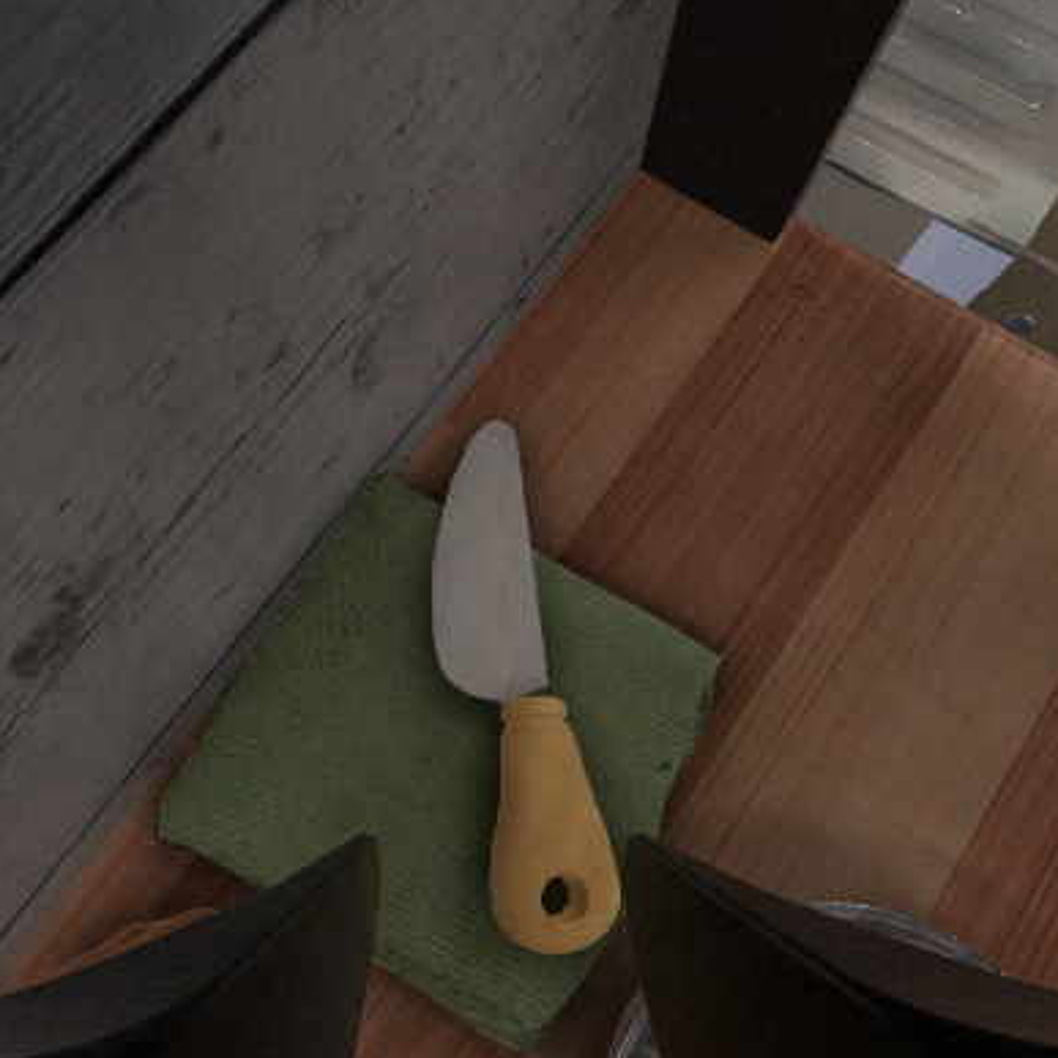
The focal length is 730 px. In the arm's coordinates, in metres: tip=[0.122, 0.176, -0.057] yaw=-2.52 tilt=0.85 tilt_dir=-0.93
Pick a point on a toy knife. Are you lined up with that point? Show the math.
Toy knife: at (477, 657)
Where the gripper would land if lowered vertically: (498, 838)
Error right in the image ≈ -0.005 m
Error up in the image ≈ 0.041 m
Image right, in the arm's axes = (cos(yaw), sin(yaw)) = (cos(-2.52), sin(-2.52)) = (-0.813, -0.582)
Image up, in the arm's axes = (-sin(yaw), cos(yaw)) = (0.582, -0.813)
Move = error right * image right + error up * image up = -0.005 * (-0.813, -0.582) + 0.041 * (0.582, -0.813) = (0.028, -0.030) m
Target = tip + move = (0.122, 0.176) + (0.028, -0.030) = (0.150, 0.146) m
Length of the move = sqrt(0.028^2 + (-0.030)^2) = 0.041 m
Lined up (within 0.02 m)? 0.041 >= 0.02, so no
